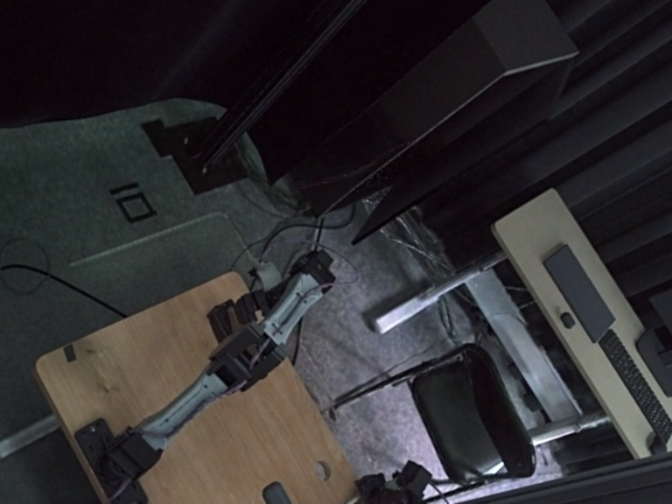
From where the picture was taken, pixel (47, 425) is about 6.3ft away.
From where the picture was taken, pixel (220, 17) is about 7.1ft away.
From where the picture was taken, pixel (181, 431) is about 5.1ft away.
From where the picture was taken, pixel (568, 220) is about 9.4ft away.
From where the picture was taken, pixel (29, 119) is about 6.8ft away.
From where the picture was taken, pixel (266, 52) is about 8.1ft away.
